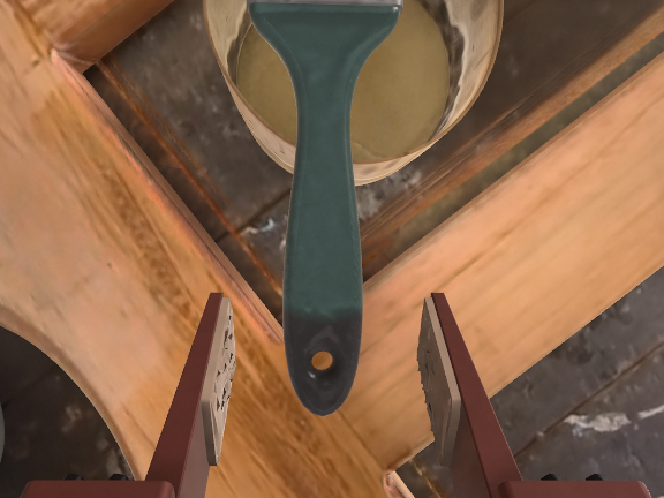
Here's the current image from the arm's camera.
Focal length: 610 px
**Question:** Calculate the distance from the spot at (x=269, y=77) to the green handled paint brush @ (x=318, y=63). Use centimetres.
**Answer:** 9.3 cm

**Question:** Which is closer to the camera if you compare the spot at (x=14, y=119) and the green handled paint brush @ (x=318, y=63)?
**Answer:** Closer: the green handled paint brush @ (x=318, y=63)

**Question:** Measure the spot at (x=295, y=306) to the spot at (x=588, y=460), straight line. Use centimetres.
**Answer:** It comes to 21.9 cm.

**Question:** Is the spot at (x=477, y=37) set back farther from the camera than the spot at (x=128, y=414)? (Y/N)
**Answer:** N

**Question:** How far does the spot at (x=213, y=238) lie from the point of view of this shot (centimetres)?
**Answer:** About 31.3 cm.

**Question:** Tell me the distance from the viewpoint to the spot at (x=295, y=306). Use centimetres.
**Answer:** Around 18.7 cm.

